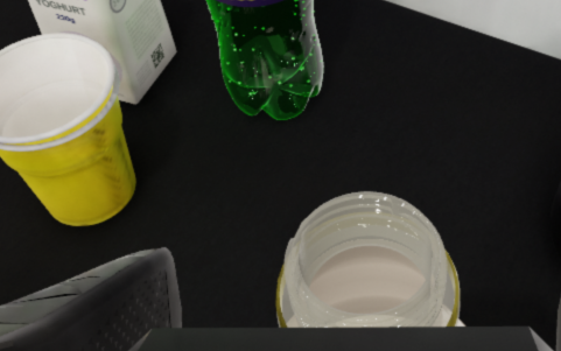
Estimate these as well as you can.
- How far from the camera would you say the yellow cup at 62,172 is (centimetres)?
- 39.3 centimetres
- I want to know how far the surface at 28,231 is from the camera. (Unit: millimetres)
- 443 millimetres
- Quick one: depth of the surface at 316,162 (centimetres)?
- 44.8 centimetres
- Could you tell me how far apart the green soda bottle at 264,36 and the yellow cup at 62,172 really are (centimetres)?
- 12.3 centimetres
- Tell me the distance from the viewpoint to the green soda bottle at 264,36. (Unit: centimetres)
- 40.9 centimetres
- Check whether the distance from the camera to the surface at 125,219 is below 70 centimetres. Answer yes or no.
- yes
